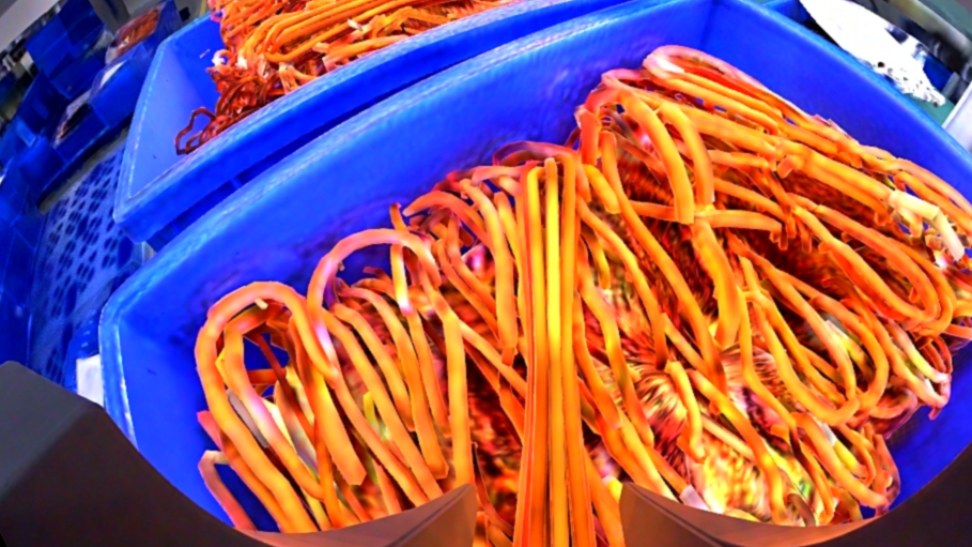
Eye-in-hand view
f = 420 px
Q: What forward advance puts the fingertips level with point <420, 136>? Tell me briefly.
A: Approx. 108 mm.
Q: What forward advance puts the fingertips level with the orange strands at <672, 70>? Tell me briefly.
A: Approx. 159 mm.
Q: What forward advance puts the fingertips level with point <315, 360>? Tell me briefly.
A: Approx. 32 mm.
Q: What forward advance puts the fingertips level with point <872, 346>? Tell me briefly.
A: Approx. 48 mm.
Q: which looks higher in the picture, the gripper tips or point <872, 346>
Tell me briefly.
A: In the picture, point <872, 346> appears higher than the gripper tips.
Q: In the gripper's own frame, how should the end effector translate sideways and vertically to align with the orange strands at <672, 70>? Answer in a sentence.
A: Go 71 mm right and 126 mm up.
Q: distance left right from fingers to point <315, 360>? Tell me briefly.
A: 82 mm left.
